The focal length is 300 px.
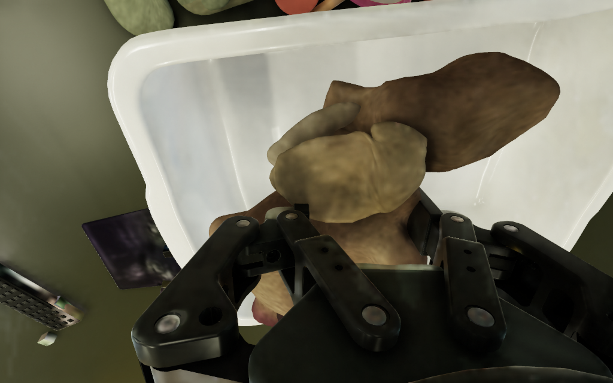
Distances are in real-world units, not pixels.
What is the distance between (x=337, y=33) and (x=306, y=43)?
1.7cm

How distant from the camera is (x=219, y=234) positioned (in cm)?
10.7

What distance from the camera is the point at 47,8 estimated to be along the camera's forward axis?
221 millimetres

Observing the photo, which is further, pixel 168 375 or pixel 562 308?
pixel 562 308

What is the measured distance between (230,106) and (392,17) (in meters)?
0.162

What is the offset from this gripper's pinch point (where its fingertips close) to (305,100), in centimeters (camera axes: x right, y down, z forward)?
(-2.8, -8.7, 11.1)

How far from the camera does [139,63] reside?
15.8cm

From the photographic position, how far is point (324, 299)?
84mm

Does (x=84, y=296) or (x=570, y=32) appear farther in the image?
(x=84, y=296)

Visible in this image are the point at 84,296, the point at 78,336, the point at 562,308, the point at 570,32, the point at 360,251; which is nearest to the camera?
the point at 562,308

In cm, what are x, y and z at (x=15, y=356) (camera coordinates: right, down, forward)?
(-43.9, 24.8, 45.8)

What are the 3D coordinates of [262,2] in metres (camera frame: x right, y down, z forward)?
(-0.034, -0.147, 0.236)

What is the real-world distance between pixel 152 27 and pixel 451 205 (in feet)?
1.196

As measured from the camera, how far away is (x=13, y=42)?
23.0cm

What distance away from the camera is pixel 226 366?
0.072m

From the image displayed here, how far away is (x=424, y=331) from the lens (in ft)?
0.249

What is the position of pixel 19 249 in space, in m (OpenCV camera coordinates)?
(-0.324, 0.065, 0.343)

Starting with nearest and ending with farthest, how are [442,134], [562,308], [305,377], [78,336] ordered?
[305,377]
[562,308]
[442,134]
[78,336]

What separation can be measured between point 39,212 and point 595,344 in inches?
16.88

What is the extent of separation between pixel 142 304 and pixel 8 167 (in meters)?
0.236

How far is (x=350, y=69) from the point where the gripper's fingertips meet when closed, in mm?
151

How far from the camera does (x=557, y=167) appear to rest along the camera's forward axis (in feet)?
0.945

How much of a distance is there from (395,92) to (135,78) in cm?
13.3

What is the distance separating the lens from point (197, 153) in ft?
0.853

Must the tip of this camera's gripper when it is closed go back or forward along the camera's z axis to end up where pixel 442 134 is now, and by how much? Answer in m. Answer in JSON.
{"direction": "back", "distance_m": 0.040}

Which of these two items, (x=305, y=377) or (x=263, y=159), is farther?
(x=263, y=159)

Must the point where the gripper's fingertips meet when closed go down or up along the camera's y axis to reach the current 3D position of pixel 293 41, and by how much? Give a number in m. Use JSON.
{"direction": "up", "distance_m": 0.083}
